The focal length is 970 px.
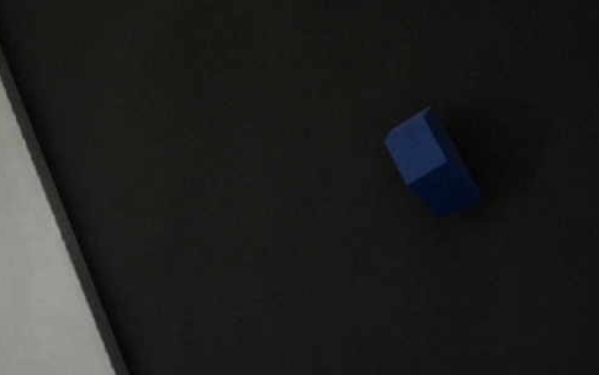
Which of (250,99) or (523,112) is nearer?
(523,112)

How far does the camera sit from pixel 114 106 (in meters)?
0.239

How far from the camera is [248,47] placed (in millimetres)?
226

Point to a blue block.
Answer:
(414, 138)

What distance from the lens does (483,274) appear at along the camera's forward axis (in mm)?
198

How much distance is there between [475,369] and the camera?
196 millimetres

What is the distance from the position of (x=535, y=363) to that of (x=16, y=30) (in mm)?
155

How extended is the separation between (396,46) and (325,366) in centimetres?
7.1

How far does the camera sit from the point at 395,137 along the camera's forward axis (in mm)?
182

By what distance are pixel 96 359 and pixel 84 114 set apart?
6.1 cm

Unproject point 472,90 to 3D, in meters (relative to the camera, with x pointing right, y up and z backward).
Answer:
(0.036, 0.020, -0.204)

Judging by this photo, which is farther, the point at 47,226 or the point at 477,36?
the point at 47,226

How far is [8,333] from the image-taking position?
0.774 feet

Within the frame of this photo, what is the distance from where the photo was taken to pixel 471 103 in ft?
0.667

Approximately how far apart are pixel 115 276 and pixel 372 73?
0.078 metres

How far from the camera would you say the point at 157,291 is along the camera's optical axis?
0.747 feet

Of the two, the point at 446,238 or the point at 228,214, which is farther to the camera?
the point at 228,214

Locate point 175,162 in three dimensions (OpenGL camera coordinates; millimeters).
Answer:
(-29, 6, -230)
